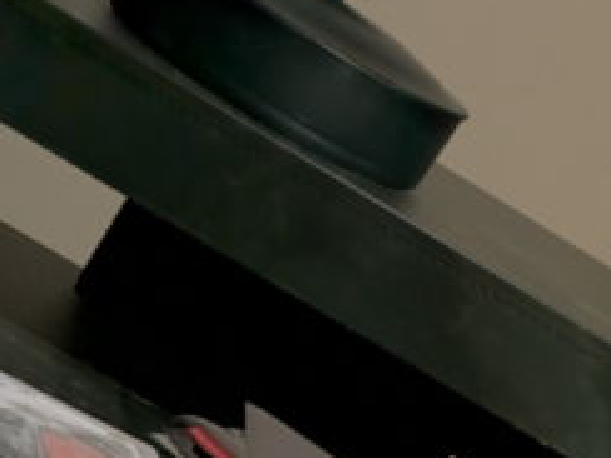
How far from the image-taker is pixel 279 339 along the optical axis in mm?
1891

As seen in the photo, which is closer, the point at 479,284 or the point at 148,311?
the point at 479,284

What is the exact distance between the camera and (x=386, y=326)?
4.915 ft

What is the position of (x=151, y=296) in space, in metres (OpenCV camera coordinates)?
(-0.137, 0.060, 1.882)

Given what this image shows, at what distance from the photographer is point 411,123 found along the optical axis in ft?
4.989

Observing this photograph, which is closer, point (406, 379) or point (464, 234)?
point (464, 234)

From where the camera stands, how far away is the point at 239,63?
147.7 cm

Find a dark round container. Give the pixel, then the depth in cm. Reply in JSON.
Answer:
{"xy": [194, 8], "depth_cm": 149.0}

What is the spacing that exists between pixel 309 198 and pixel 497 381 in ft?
0.621

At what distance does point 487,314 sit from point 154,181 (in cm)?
25.4

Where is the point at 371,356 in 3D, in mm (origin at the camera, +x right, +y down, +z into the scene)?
(60, 115, 1895)

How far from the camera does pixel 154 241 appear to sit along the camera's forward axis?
1.872 meters

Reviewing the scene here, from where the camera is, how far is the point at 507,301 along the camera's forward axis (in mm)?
1491

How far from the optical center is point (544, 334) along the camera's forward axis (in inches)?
59.08

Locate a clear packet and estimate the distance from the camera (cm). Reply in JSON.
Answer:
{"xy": [8, 424], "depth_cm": 138.9}

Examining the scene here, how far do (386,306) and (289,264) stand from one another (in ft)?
0.249

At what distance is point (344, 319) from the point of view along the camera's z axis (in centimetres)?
149.7

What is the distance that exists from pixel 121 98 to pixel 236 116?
80 millimetres

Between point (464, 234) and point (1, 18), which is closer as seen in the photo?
point (1, 18)
